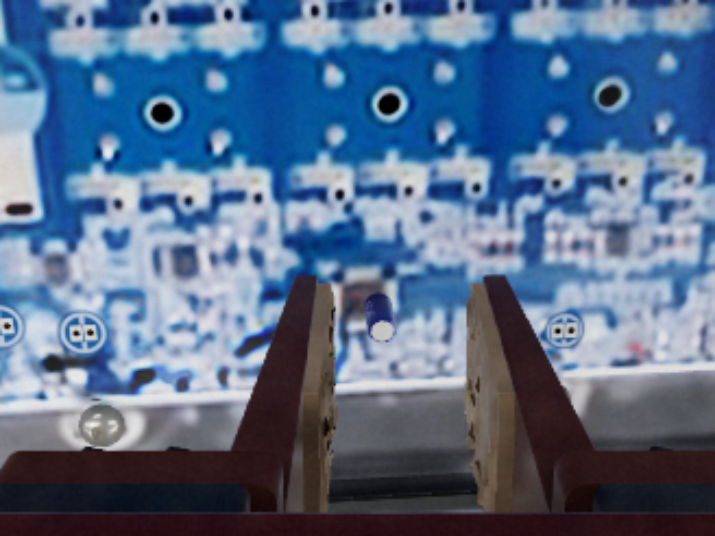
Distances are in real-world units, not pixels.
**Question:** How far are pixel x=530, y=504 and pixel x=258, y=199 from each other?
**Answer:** 8.3 centimetres.

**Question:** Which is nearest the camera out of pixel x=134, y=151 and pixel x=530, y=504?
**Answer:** Pixel x=530, y=504.

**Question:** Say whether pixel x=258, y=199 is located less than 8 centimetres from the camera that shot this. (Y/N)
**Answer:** N.

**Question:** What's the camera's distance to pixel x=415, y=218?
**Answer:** 18.5 centimetres.

